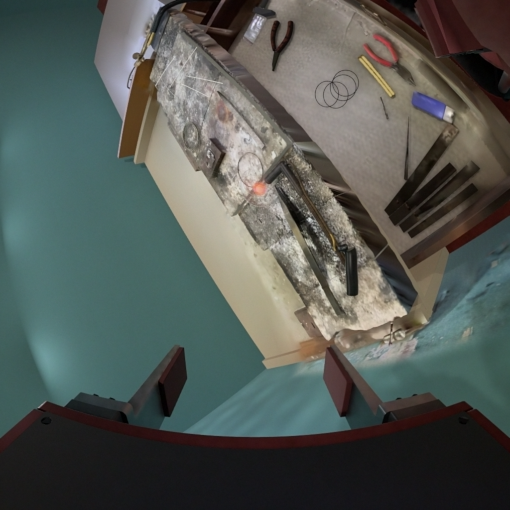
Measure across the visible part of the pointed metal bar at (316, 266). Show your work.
Physical span ≈ 23.7 cm
Edge pixels: (274, 185), (341, 314)
Span in pixels = √((341 - 274)² + (314 - 185)²) = 145 px
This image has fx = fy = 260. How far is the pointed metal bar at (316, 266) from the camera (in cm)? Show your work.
Depth = focal length × physical span / span in pixels = 260 × 23.7 / 145 = 42.5 cm
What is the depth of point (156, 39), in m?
0.51
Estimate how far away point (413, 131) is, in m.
0.40
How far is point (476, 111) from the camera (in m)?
0.29
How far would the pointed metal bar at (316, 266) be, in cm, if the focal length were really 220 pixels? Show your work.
Depth = focal length × physical span / span in pixels = 220 × 23.7 / 145 = 36.0 cm
